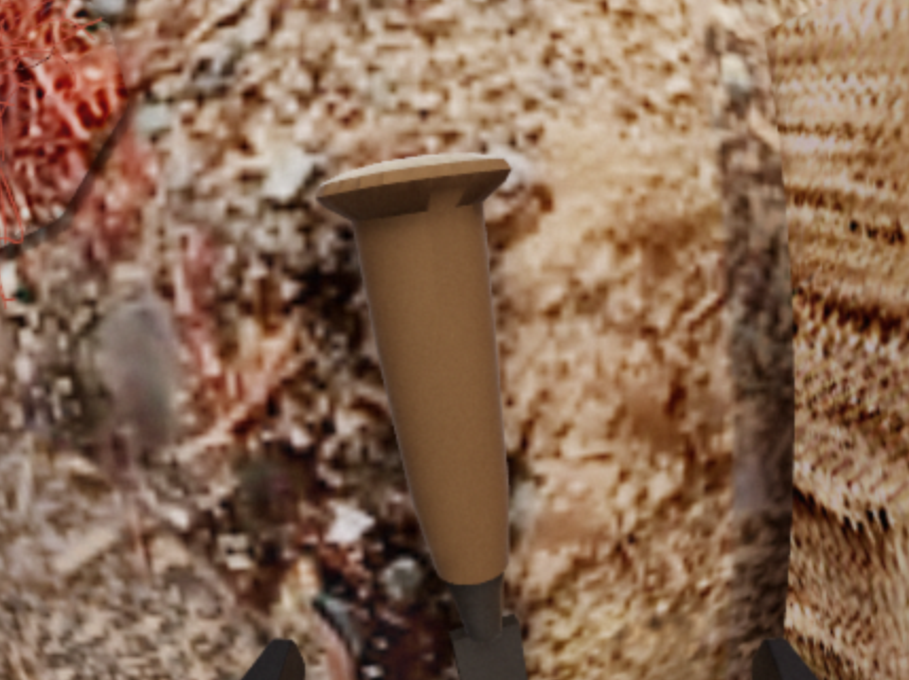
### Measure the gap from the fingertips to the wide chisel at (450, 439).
3.0 inches

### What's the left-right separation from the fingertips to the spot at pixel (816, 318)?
3.3 inches right

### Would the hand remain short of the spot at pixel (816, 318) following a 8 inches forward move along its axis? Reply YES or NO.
NO

